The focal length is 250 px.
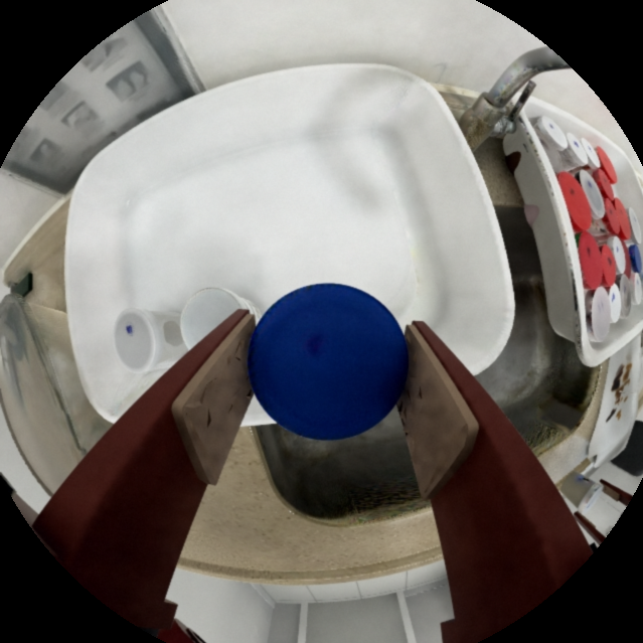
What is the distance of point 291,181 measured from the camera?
0.573ft

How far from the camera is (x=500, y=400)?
11.45 inches

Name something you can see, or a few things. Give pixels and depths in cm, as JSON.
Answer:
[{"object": "metal tap", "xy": [486, 115], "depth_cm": 10.5}]

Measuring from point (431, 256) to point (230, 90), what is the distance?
200 mm

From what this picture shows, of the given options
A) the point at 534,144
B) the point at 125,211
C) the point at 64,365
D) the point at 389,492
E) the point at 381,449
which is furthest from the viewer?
the point at 381,449

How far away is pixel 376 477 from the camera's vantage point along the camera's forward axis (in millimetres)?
263

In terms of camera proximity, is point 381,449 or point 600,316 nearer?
point 600,316

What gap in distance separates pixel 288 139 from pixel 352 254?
120 millimetres

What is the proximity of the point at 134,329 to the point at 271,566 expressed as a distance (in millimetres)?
320

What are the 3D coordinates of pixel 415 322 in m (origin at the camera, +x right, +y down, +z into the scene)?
(0.025, 0.000, 0.063)

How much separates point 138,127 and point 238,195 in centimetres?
11.2

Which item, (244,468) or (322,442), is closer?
(244,468)

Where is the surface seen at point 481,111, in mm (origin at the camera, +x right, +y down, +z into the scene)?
(117, -154, 105)

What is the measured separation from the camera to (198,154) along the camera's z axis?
0.16 m

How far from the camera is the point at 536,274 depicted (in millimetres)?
273

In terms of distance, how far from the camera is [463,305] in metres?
0.15

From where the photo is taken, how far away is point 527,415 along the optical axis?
26.7 centimetres

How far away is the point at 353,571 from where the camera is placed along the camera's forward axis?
0.19m
